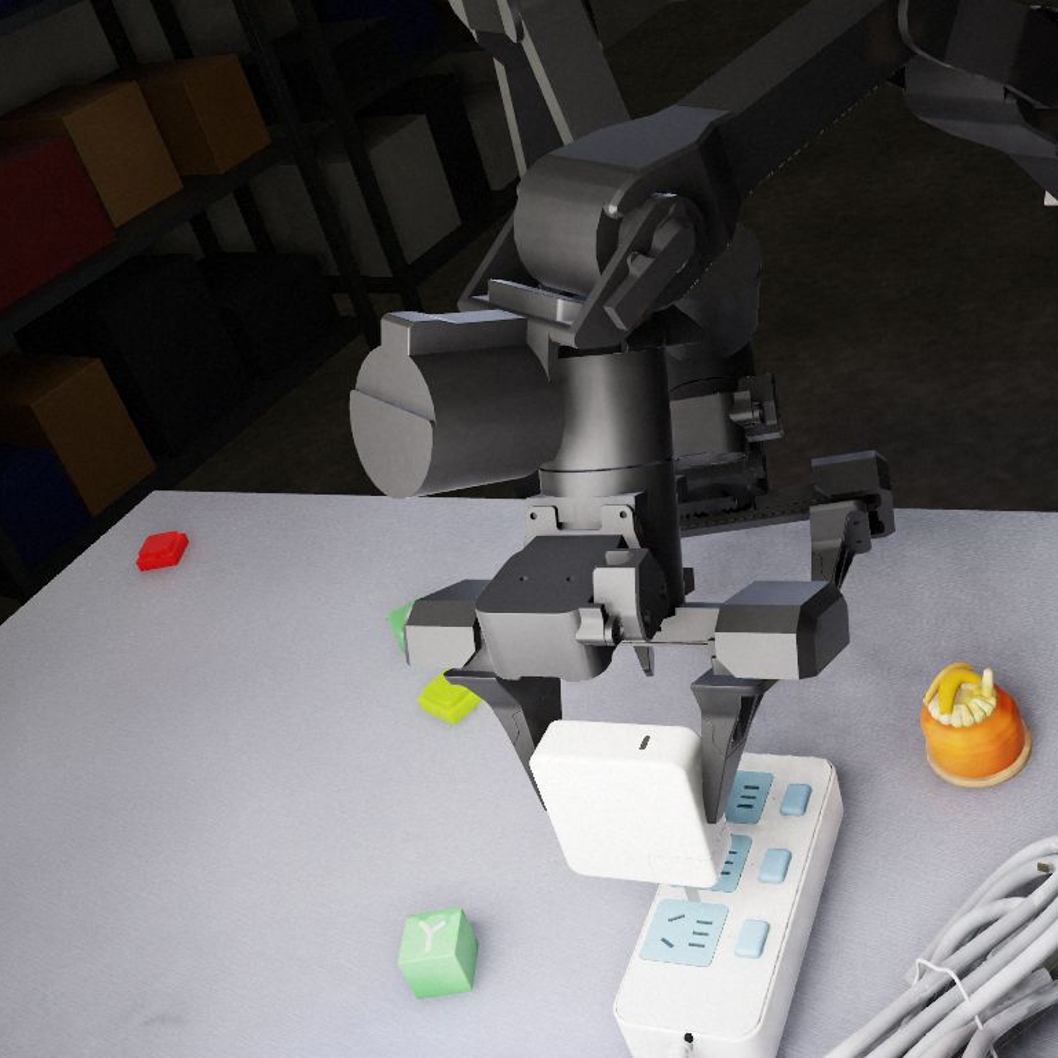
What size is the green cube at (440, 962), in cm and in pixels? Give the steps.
Physical span ≈ 3.9 cm
Edges: (432, 912), (445, 994)
Apparent span = sqrt((445 - 432)^2 + (994 - 912)^2) = 83 px
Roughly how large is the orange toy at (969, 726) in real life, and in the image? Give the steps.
Physical span ≈ 6.4 cm
Edges: (941, 671), (998, 784)
Apparent span = sqrt((998 - 941)^2 + (784 - 671)^2) = 127 px
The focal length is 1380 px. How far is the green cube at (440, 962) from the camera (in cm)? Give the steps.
Distance from the camera = focal length * physical span / apparent span = 1380 * 3.9 / 83 = 64.8 cm
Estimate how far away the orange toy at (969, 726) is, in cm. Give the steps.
Distance from the camera = focal length * physical span / apparent span = 1380 * 6.4 / 127 = 69.5 cm
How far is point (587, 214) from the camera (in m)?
0.521
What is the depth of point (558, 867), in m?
0.728
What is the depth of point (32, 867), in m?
0.828
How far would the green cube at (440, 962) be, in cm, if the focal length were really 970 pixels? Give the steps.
Distance from the camera = focal length * physical span / apparent span = 970 * 3.9 / 83 = 45.6 cm
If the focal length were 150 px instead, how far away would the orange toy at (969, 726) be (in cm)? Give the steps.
Distance from the camera = focal length * physical span / apparent span = 150 * 6.4 / 127 = 7.6 cm
